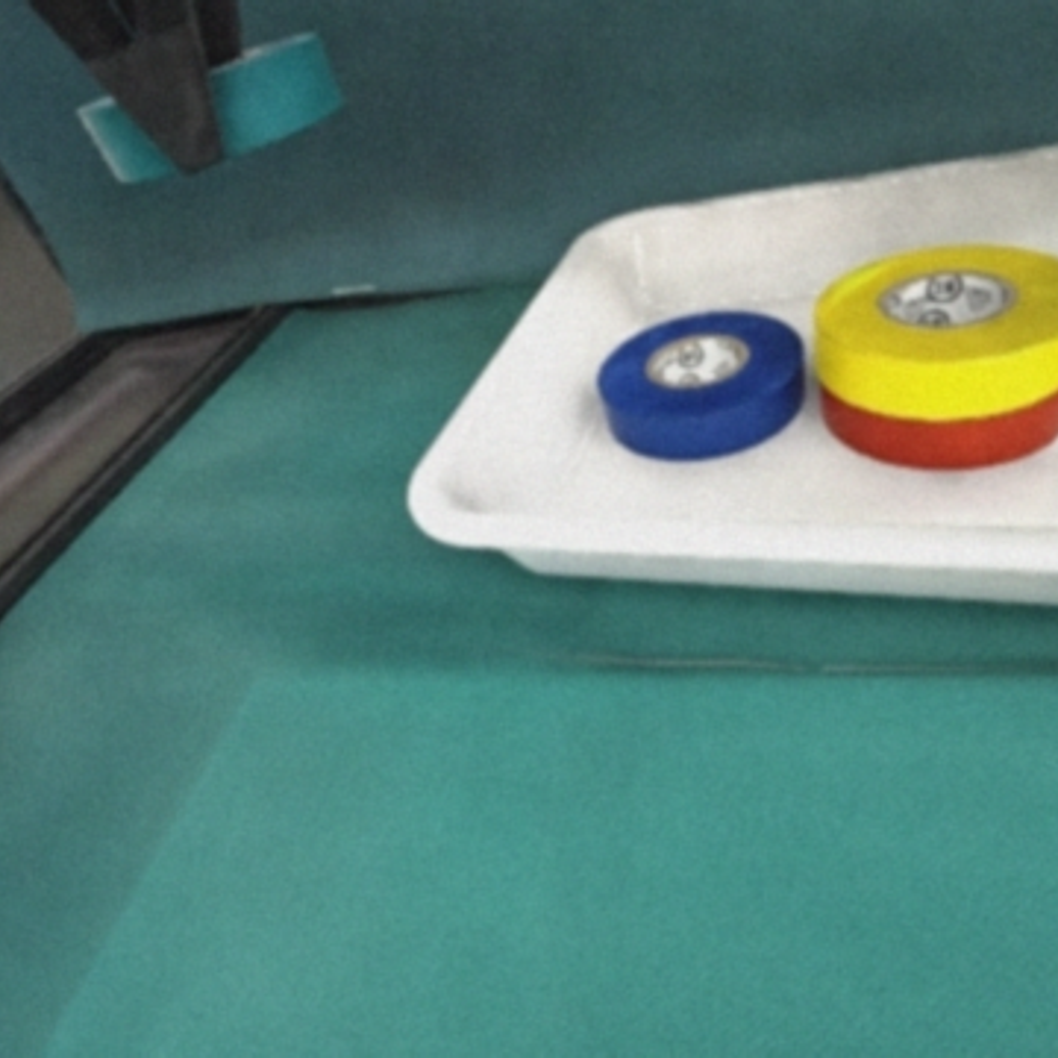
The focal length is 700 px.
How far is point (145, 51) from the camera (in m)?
0.164
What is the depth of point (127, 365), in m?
0.503
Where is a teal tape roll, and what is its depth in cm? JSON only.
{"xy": [283, 77], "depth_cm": 19.3}
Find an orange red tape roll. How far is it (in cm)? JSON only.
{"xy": [1050, 412], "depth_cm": 19.8}
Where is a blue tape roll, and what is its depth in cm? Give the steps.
Pixel: (756, 395)
Edges: (597, 386), (804, 386)
Apparent size = 804 - 597 = 207 px
Real size ≈ 7.4 cm
Distance from the camera = focal length × real size / apparent size = 700 × 7.4 / 207 = 25.0 cm
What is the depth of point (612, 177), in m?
0.376
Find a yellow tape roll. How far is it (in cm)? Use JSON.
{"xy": [918, 339], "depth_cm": 19.9}
